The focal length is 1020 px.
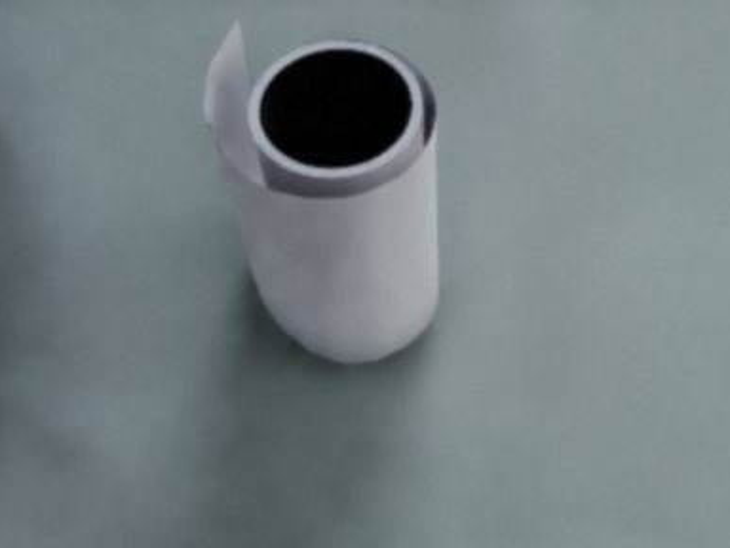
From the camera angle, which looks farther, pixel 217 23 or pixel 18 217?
pixel 217 23

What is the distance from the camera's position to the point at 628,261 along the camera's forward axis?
0.686 ft

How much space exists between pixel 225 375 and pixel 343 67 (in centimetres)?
6.8

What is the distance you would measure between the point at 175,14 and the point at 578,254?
116 mm

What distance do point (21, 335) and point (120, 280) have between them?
0.073 feet

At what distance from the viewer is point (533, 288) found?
0.681ft

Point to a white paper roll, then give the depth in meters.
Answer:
(289, 176), 0.157 meters

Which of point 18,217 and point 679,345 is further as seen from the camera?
point 18,217

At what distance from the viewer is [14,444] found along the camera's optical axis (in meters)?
0.198

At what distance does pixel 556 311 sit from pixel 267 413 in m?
0.061

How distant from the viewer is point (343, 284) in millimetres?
173

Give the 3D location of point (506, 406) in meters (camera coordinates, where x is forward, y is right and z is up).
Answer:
(0.195, 0.027, -0.025)

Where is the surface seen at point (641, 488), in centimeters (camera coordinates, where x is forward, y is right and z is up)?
(18.5, 5.1, -3.9)

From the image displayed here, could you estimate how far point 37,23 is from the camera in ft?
0.832

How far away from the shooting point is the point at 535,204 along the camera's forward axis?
218 mm

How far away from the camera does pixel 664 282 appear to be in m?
0.206

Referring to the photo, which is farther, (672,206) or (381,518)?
(672,206)

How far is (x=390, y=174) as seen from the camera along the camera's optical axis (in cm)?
15.8
